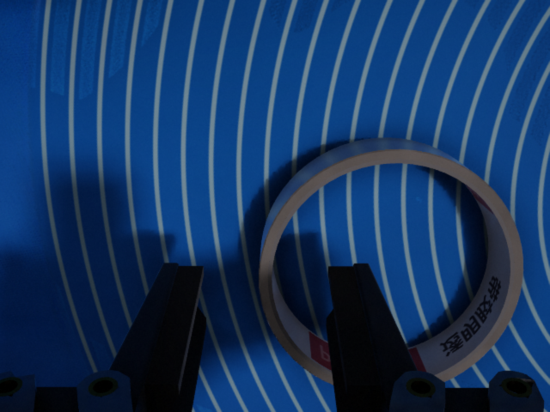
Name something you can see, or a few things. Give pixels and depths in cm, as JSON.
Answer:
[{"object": "tape roll", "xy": [500, 285], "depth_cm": 20.9}]

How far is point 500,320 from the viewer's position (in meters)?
0.206

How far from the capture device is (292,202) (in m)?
0.195

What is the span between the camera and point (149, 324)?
0.158 metres

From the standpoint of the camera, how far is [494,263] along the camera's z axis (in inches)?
8.50

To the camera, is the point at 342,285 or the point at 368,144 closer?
the point at 342,285

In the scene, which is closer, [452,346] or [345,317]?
[345,317]

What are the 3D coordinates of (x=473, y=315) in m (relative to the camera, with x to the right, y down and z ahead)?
(0.070, 0.039, 0.222)

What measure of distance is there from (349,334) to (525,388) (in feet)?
0.140

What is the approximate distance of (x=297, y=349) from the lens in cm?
20.9

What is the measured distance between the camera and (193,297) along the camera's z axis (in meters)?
0.171

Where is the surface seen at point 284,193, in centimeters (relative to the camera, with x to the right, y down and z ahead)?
(0.3, -0.4, 20.8)

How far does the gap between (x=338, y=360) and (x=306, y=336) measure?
52mm

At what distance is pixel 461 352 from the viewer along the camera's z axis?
0.213 metres

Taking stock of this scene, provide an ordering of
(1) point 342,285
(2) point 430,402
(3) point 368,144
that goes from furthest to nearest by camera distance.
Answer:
(3) point 368,144, (1) point 342,285, (2) point 430,402

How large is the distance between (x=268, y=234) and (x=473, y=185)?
65 millimetres

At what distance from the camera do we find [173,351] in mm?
149
